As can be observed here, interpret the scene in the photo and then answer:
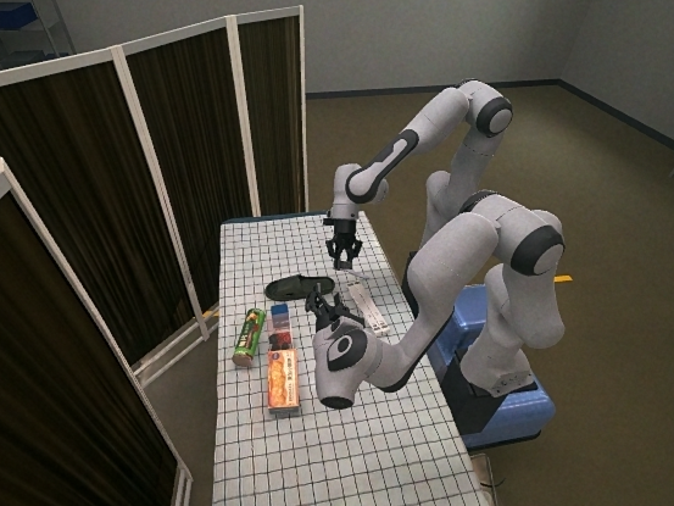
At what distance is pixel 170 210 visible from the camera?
5.062 feet

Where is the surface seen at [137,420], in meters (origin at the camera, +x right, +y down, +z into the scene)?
(-0.588, 0.491, 1.075)

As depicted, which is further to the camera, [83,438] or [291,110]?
[291,110]

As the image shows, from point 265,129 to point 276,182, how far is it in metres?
0.303

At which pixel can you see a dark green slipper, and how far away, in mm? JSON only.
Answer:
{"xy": [279, 290], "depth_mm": 1424}

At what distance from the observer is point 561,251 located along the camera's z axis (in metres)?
0.711

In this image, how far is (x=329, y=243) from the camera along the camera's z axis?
1.255 meters

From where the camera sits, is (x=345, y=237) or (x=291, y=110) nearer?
(x=345, y=237)

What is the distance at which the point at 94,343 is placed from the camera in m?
0.857

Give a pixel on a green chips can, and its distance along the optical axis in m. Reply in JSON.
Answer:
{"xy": [252, 338], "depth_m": 1.237}

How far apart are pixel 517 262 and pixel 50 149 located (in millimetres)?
1290

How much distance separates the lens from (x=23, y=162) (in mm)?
1070

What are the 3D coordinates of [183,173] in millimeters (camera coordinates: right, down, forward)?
(-629, -323, 1544)

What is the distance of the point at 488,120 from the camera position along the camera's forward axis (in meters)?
1.085

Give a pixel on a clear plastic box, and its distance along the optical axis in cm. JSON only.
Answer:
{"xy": [282, 338], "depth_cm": 121.6}

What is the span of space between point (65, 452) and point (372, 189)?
0.969 m

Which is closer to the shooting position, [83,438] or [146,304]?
[83,438]

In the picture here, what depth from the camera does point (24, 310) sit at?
0.649 m

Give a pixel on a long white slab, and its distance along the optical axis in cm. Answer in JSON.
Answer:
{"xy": [360, 290], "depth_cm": 147.4}

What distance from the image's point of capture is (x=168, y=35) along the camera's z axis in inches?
50.24

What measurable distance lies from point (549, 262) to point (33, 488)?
40.45 inches
